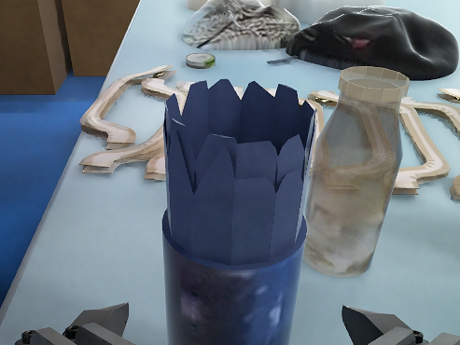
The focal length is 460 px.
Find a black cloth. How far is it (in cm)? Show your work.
Pixel: (416, 53)
Endpoints: (298, 31), (458, 50)
Apparent span = sqrt((458 - 298)^2 + (50 - 31)^2) = 161 px
Actual span: about 29.0 cm
Distance = focal length * actual span / apparent span = 460 * 29.0 / 161 = 82.9 cm
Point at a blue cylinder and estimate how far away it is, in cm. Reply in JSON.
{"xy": [215, 194], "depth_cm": 16.6}
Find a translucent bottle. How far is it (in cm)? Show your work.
Pixel: (356, 195)
Endpoints: (323, 273), (382, 68)
Apparent span = sqrt((382 - 323)^2 + (273 - 68)^2) = 213 px
Actual span: about 16.7 cm
Distance = focal length * actual span / apparent span = 460 * 16.7 / 213 = 36.1 cm
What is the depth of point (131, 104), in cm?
67.2
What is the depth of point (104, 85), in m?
0.735
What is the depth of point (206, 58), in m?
0.813
